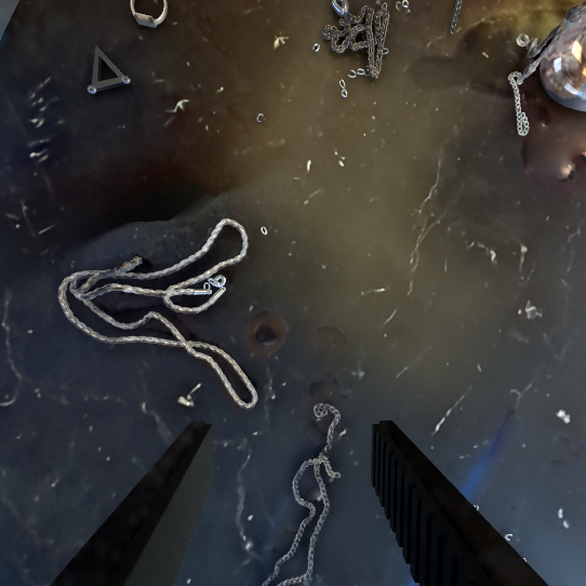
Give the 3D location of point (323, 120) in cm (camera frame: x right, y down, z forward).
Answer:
(1.5, -8.8, 14.6)

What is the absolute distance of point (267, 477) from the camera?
14.8 cm

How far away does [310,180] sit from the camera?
0.15 metres

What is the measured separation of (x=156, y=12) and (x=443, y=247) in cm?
19.0

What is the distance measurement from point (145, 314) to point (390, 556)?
0.630ft

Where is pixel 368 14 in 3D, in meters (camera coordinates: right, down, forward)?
(0.036, -0.135, 0.140)

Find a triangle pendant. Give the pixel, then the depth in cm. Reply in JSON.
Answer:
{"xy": [97, 81], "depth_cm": 13.9}

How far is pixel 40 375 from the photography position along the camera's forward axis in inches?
5.62

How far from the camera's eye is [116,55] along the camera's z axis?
0.466 ft

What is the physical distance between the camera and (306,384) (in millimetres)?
148

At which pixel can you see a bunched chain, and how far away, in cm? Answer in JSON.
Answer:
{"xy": [325, 30], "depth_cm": 14.3}

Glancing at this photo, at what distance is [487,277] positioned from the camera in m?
0.15

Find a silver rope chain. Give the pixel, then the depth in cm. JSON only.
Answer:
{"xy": [120, 270], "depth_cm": 12.2}

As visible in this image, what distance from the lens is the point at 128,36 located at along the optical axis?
0.14 meters

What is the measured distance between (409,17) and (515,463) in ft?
0.80

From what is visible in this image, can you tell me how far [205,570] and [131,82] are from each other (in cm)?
26.6

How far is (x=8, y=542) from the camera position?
0.14 m
